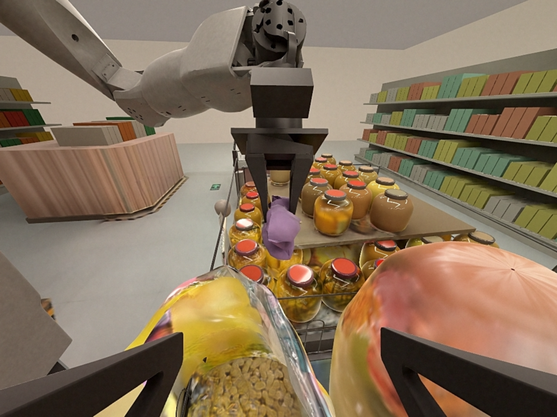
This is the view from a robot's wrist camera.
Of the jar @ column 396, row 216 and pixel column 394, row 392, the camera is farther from the jar @ column 396, row 216.
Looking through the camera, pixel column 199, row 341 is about 0.325 metres away.
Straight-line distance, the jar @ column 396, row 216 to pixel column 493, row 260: 0.454 metres.
